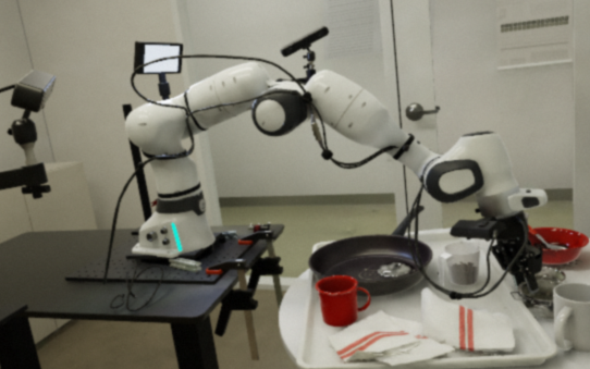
Judging from the image, how far is the red cup at (339, 296) from the clear plastic cup at (459, 257)?
=> ~312 mm.
Identify the one closer to the camera: the clear plastic cup at (459, 257) or the red striped towel at (440, 318).
=> The red striped towel.
Distance of the surface at (458, 360) from the lens?
=> ~857 mm.
How far from the camera would you say the white mug at (574, 303) is?
=> ~874 mm.
